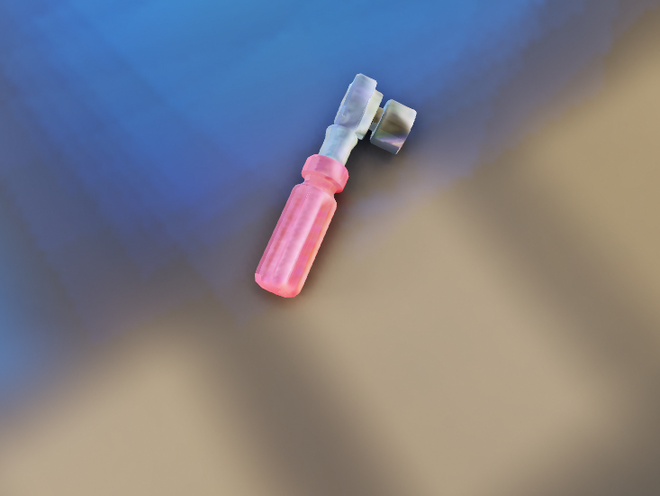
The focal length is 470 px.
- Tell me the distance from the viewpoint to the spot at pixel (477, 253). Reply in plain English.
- The depth of the spot at pixel (477, 253) is 0.272 meters.
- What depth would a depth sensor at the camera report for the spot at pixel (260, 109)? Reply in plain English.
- From the viewpoint of this photo, the spot at pixel (260, 109) is 0.300 meters away.
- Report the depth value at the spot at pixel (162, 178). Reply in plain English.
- The distance from the camera to the spot at pixel (162, 178) is 0.286 meters.
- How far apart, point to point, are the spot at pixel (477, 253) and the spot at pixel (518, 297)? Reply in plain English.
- distance from the spot at pixel (477, 253) to the spot at pixel (518, 297) is roughly 0.032 meters
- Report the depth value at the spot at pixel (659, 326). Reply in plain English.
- The distance from the camera to the spot at pixel (659, 326) is 0.259 meters.
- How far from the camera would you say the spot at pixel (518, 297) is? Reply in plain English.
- The distance from the camera to the spot at pixel (518, 297) is 0.264 meters.
